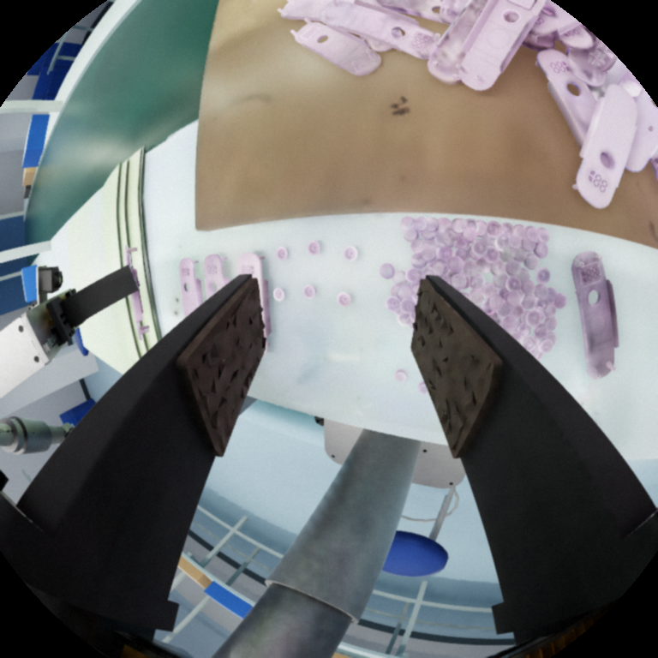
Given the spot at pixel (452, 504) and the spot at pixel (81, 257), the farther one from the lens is the spot at pixel (452, 504).
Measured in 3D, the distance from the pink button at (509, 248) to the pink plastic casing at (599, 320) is 9.0 centimeters.
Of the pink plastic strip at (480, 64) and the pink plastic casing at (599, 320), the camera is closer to the pink plastic strip.
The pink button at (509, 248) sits 14.4 centimeters from the camera.
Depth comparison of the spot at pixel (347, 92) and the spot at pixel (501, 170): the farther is the spot at pixel (347, 92).
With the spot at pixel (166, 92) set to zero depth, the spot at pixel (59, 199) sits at 32.1 centimeters.
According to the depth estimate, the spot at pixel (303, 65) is 15.3 centimeters from the camera.
